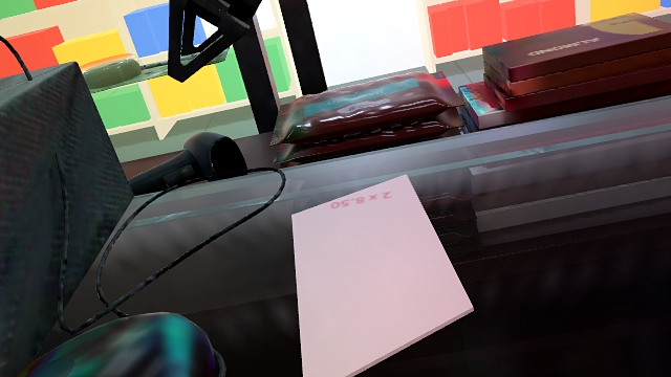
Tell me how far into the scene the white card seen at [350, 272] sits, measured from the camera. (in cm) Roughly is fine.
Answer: 26cm
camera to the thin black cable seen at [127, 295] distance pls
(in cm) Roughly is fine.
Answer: 28cm
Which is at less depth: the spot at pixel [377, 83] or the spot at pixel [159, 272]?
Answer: The spot at pixel [159, 272]
